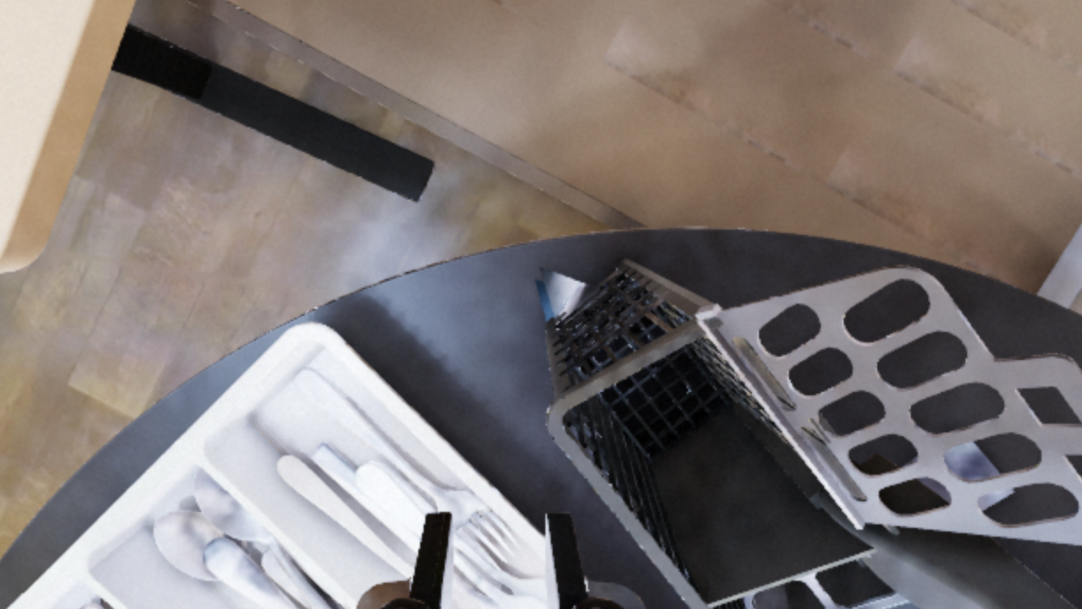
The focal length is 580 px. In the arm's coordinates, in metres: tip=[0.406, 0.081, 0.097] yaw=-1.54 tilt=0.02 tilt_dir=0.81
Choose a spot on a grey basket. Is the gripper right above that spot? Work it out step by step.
Grey basket: pixel (761, 484)
Spot straight below the gripper: (500, 364)
Gap right in the image ≈ 0.115 m
Gap up in the image ≈ -0.030 m
Image right, in the arm's axes = (cos(yaw), sin(yaw)) = (cos(-1.54), sin(-1.54)) = (0.031, -1.000)
Image up, in the arm's axes = (-sin(yaw), cos(yaw)) = (1.000, 0.031)
Move = gap right × image right + gap up × image up = 0.115 × (0.031, -1.000) + (-0.030) × (1.000, 0.031) = (-0.026, -0.116) m
Target = tip + move = (0.406, 0.081) + (-0.026, -0.116) = (0.380, -0.035) m
Distance to move = √((-0.026)² + (-0.116)²) = 0.119 m
Lined up (within 0.02 m)? 0.119 ≥ 0.02, so no
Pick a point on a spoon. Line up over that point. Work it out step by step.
Spoon: pixel (255, 586)
Spot straight below the gripper: (500, 364)
Gap right in the image ≈ -0.144 m
Gap up in the image ≈ -0.131 m
Image right, in the arm's axes = (cos(yaw), sin(yaw)) = (cos(-1.54), sin(-1.54)) = (0.031, -1.000)
Image up, in the arm's axes = (-sin(yaw), cos(yaw)) = (1.000, 0.031)
Move = gap right × image right + gap up × image up = -0.144 × (0.031, -1.000) + (-0.131) × (1.000, 0.031) = (-0.135, 0.140) m
Target = tip + move = (0.406, 0.081) + (-0.135, 0.140) = (0.271, 0.221) m
Distance to move = √((-0.135)² + 0.140²) = 0.194 m
Lined up to begin with (within 0.02 m)? 0.194 ≥ 0.02, so no
